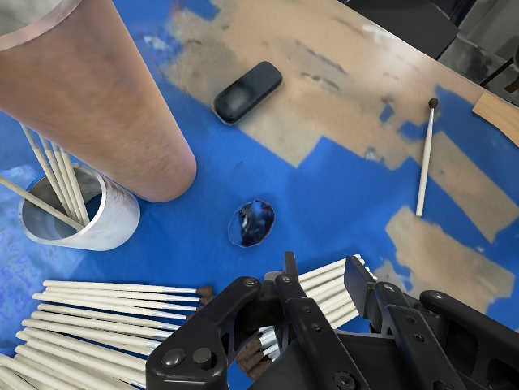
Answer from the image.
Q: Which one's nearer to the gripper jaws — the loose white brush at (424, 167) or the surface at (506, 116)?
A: the loose white brush at (424, 167)
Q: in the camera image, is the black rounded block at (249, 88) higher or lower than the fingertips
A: higher
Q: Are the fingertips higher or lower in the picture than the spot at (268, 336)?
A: higher
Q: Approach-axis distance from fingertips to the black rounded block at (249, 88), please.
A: around 207 millimetres
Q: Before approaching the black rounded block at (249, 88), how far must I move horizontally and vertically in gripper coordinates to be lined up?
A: 74 millimetres to the left, 180 millimetres up
